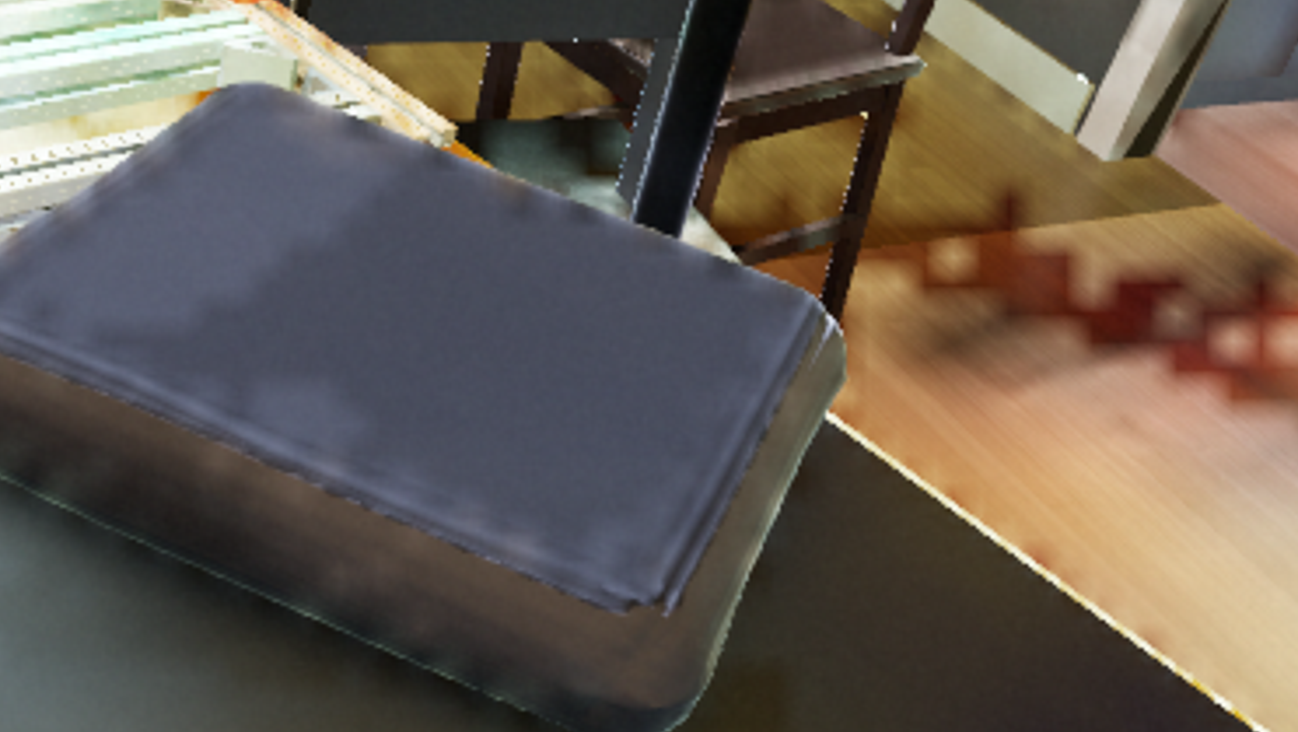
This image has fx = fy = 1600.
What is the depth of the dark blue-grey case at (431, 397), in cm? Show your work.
Real size ≈ 39.6 cm
Edges: (35, 220), (762, 545)
Size in pixels = sqrt((762 - 35)^2 + (545 - 220)^2) = 796 px
Distance from the camera = focal length * real size / size in pixels = 1600 * 39.6 / 796 = 79.6 cm
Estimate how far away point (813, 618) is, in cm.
83.4
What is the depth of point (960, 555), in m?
0.90
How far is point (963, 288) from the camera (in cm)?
269.2
